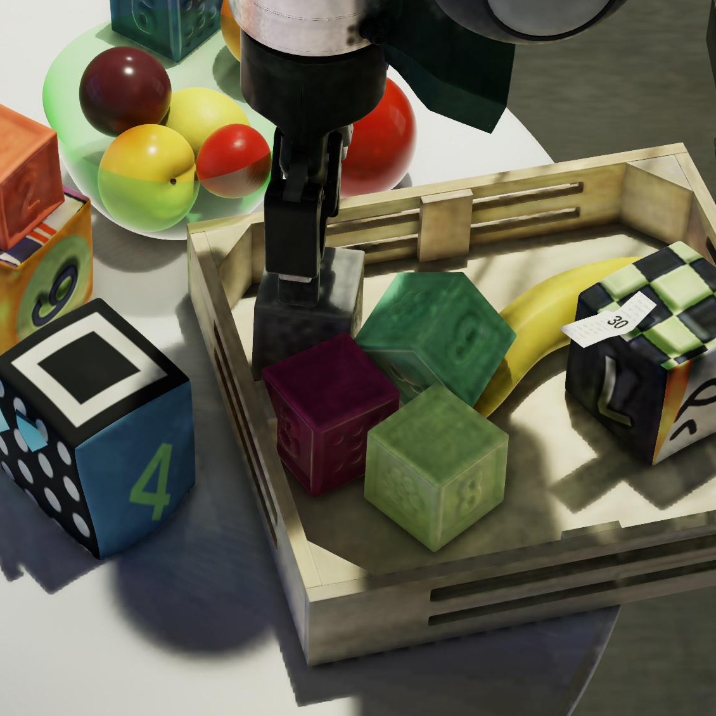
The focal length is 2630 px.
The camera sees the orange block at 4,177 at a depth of 1.39 metres.
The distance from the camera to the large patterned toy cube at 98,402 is 1.35 metres.
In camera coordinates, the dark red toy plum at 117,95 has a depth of 1.52 metres.
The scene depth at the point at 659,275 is 1.42 metres.
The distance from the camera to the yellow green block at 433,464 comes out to 1.36 metres.
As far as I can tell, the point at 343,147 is 1.41 metres from the camera.
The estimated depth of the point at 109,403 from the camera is 1.35 metres.
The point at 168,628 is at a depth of 1.35 metres.
